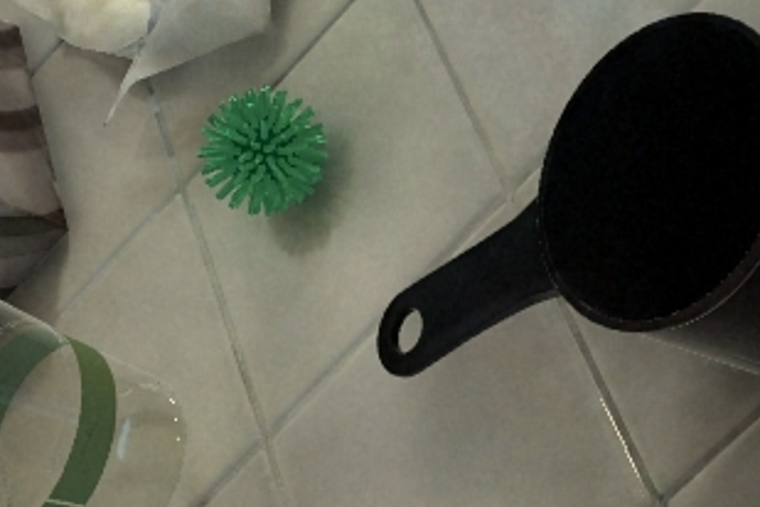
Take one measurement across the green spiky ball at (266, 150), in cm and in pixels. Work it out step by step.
True size ≈ 4.0 cm
Endpoints: (202, 167), (326, 136)
Apparent size = √((326 − 202)² + (167 − 136)²) = 128 px
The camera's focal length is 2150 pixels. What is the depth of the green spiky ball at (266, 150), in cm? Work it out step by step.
Depth = focal length × true size ÷ apparent size = 2150 × 4.0 ÷ 128 = 67.2 cm
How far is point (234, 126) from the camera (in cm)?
66.1
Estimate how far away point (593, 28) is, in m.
0.615
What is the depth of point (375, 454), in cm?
60.9
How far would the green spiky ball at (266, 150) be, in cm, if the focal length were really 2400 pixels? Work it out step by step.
Depth = focal length × true size ÷ apparent size = 2400 × 4.0 ÷ 128 = 75.0 cm
